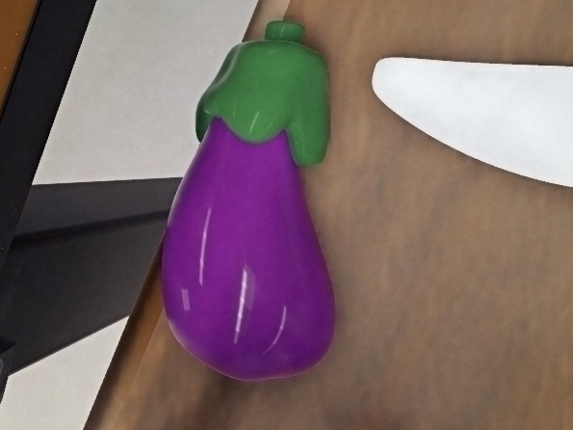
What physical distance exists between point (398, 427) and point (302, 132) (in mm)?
69

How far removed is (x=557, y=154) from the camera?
18.4cm

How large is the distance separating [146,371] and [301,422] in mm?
38

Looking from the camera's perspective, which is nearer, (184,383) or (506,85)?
(506,85)

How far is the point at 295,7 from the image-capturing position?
7.71 inches

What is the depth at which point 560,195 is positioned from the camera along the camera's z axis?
0.620ft

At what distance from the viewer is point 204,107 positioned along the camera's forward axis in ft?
0.623

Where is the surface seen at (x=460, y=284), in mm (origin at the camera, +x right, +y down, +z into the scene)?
(38, 15, 193)

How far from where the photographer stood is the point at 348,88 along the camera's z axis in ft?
0.640

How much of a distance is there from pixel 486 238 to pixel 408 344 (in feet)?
0.095

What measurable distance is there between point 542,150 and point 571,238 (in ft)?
0.067

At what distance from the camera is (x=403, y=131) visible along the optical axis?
7.62 inches

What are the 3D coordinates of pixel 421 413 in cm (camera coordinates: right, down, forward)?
(3.0, 4.4, 19.6)

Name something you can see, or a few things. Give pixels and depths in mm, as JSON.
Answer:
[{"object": "purple toy eggplant", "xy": [238, 201], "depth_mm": 182}]

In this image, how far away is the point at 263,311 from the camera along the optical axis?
18.0 cm

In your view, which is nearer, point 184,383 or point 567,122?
point 567,122

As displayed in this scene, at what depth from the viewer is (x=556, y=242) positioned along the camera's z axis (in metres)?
0.190

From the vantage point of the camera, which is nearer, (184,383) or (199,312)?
(199,312)
